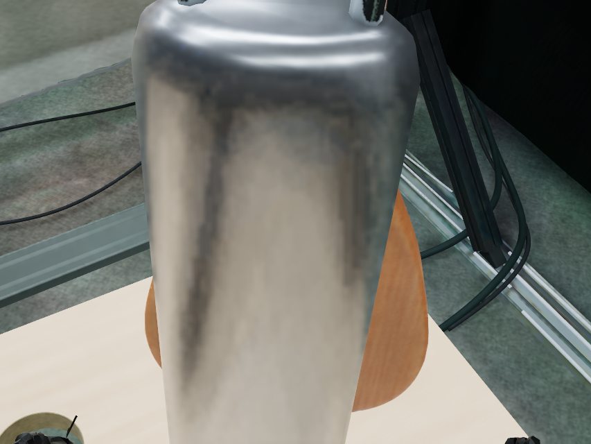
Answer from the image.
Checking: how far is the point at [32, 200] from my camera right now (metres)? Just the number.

1.406

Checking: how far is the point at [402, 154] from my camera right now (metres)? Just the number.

0.064

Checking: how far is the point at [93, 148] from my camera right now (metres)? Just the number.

1.503

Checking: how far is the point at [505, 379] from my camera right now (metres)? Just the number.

1.225

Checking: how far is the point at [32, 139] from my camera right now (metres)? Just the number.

1.507

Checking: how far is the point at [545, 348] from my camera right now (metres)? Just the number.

1.267

